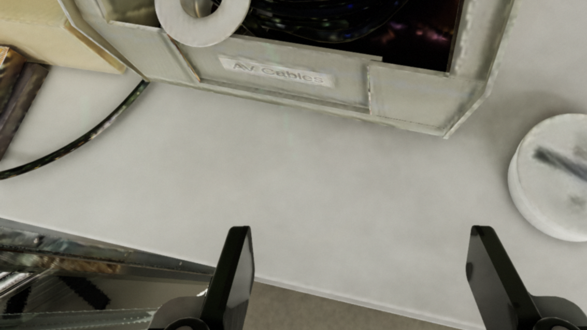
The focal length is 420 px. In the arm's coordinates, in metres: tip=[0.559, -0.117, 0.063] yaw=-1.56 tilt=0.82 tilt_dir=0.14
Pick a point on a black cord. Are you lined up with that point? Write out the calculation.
Black cord: pixel (46, 159)
Where the gripper would land if lowered vertically: (372, 256)
Error right in the picture ≈ -0.207 m
Error up in the picture ≈ 0.060 m
Picture right, in the arm's axes = (cos(yaw), sin(yaw)) = (cos(-1.56), sin(-1.56)) = (0.011, -1.000)
Picture up, in the arm's axes = (-sin(yaw), cos(yaw)) = (1.000, 0.011)
Move = error right × picture right + error up × picture up = -0.207 × (0.011, -1.000) + 0.060 × (1.000, 0.011) = (0.058, 0.208) m
New position = tip + move = (0.559, -0.117) + (0.058, 0.208) = (0.617, 0.091) m
Length of the move = √(0.058² + 0.208²) = 0.216 m
Lined up (within 0.02 m)? 0.216 ≥ 0.02, so no
